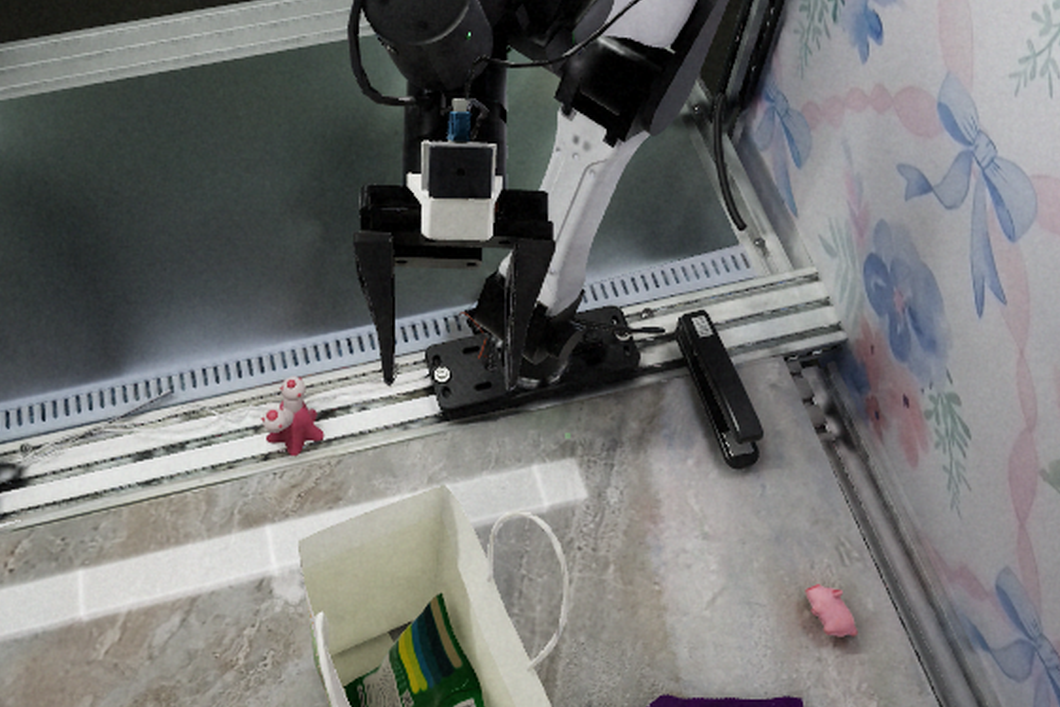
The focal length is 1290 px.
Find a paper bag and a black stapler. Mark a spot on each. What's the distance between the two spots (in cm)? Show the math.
Paper bag: pixel (350, 626), depth ~ 106.2 cm
Black stapler: pixel (734, 422), depth ~ 118.5 cm
Gap in the image plane ~ 37.1 cm
Depth gap = 118.5 - 106.2 = 12.3 cm
Total distance = sqrt(gap in the image plane**2 + depth gap**2) = sqrt(37.1**2 + 12.3**2) = 39.1 cm
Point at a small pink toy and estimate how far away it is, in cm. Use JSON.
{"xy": [832, 622], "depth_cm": 109.6}
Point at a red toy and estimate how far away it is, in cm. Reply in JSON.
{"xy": [299, 422], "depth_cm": 120.0}
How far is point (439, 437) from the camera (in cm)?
122.1
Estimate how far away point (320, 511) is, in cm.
117.5
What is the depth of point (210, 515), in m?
1.172
